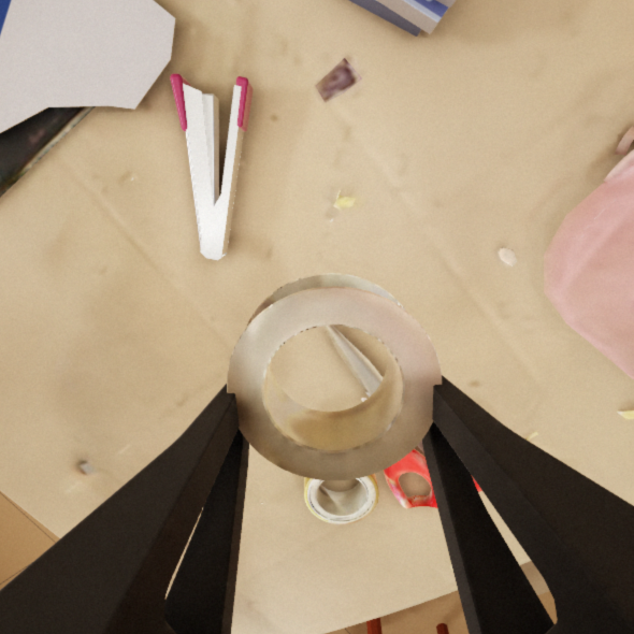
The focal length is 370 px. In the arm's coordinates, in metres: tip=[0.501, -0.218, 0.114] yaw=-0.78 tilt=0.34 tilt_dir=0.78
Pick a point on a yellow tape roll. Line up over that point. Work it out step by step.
Yellow tape roll: pixel (361, 500)
Where the gripper would land: (319, 286)
Gap right in the image ≈ 0.022 m
Gap up in the image ≈ -0.153 m
Image right, in the arm's axes = (cos(yaw), sin(yaw)) = (cos(-0.78), sin(-0.78)) = (0.711, -0.703)
Image up, in the arm's axes = (-sin(yaw), cos(yaw)) = (0.703, 0.711)
Move = gap right × image right + gap up × image up = 0.022 × (0.711, -0.703) + (-0.153) × (0.703, 0.711) = (-0.092, -0.124) m
Target = tip + move = (0.501, -0.218) + (-0.092, -0.124) = (0.409, -0.342) m
Length of the move = √((-0.092)² + (-0.124)²) = 0.154 m
Lined up before the move (within 0.02 m)? 0.154 ≥ 0.02, so no
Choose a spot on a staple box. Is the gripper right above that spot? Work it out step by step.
Staple box: pixel (405, 1)
Where the gripper would land: (319, 286)
Gap right in the image ≈ 0.046 m
Gap up in the image ≈ 0.138 m
Image right, in the arm's axes = (cos(yaw), sin(yaw)) = (cos(-0.78), sin(-0.78)) = (0.711, -0.703)
Image up, in the arm's axes = (-sin(yaw), cos(yaw)) = (0.703, 0.711)
Move = gap right × image right + gap up × image up = 0.046 × (0.711, -0.703) + 0.138 × (0.703, 0.711) = (0.130, 0.066) m
Target = tip + move = (0.501, -0.218) + (0.130, 0.066) = (0.631, -0.152) m
Length of the move = √(0.130² + 0.066²) = 0.146 m
Lined up (within 0.02 m)? 0.146 ≥ 0.02, so no
